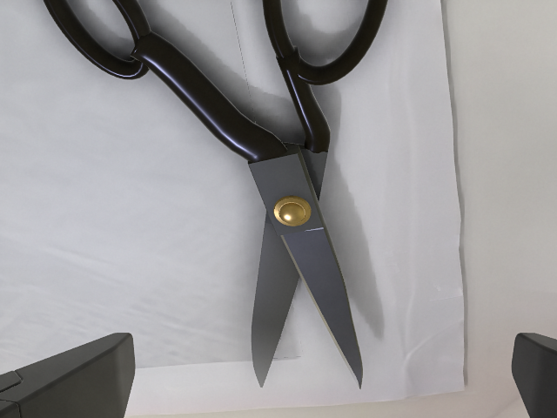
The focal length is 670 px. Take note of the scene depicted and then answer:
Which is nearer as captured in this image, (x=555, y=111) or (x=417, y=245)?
(x=555, y=111)

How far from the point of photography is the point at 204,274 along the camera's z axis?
367 millimetres

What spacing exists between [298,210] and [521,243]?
130mm

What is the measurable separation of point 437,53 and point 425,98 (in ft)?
0.072

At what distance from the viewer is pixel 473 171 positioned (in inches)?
12.75

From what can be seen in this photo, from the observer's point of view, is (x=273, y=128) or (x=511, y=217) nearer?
(x=273, y=128)

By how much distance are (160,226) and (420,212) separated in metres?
0.133

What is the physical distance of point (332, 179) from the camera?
0.323 metres

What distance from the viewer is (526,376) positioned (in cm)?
14.3

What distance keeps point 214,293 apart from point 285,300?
4.4 centimetres

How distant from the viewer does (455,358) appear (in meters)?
0.417

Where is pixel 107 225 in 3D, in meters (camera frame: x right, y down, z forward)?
(-0.088, 0.008, 0.343)

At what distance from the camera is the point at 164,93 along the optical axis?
29.1cm

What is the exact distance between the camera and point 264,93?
0.955 ft

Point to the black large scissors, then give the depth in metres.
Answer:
[314,254], 0.330 metres

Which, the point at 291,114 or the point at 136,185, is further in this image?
the point at 136,185

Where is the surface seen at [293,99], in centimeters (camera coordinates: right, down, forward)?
(0.6, -4.6, 27.9)

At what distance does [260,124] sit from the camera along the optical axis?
0.302 meters
